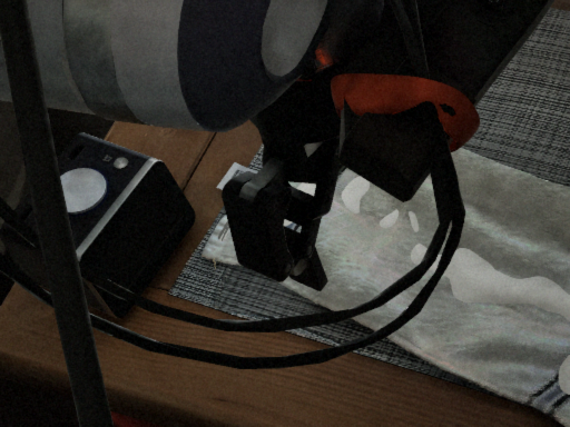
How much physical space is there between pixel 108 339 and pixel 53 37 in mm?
469

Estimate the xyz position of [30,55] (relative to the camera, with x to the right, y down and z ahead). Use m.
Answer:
(-0.037, -0.023, 0.212)

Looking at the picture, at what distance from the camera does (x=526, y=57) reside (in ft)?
3.458

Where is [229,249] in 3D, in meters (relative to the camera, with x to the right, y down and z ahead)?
(-0.038, 0.025, 0.986)

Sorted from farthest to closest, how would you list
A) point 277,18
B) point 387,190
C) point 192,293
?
point 192,293
point 387,190
point 277,18

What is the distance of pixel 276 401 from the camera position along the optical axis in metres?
0.909

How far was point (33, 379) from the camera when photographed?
968 mm

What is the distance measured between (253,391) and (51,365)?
0.142m

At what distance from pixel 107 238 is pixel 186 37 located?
0.457 meters

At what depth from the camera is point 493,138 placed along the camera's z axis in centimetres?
101.3

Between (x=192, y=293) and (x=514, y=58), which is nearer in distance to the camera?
(x=192, y=293)

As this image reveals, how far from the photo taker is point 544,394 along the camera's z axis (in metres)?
0.870

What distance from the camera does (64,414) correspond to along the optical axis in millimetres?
1569

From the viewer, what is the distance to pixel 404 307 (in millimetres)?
924

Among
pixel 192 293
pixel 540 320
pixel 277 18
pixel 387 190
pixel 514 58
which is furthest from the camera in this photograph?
pixel 514 58

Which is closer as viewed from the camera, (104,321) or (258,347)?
(104,321)

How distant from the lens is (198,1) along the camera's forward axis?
49.6 cm

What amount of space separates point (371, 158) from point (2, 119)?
2.756ft

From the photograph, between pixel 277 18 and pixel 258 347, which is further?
pixel 258 347

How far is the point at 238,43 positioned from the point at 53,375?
0.501 meters

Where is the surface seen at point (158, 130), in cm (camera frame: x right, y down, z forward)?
(-9.5, -6.2, 107.5)

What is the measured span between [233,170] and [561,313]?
26.2 cm

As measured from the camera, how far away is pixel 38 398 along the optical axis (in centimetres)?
153.8
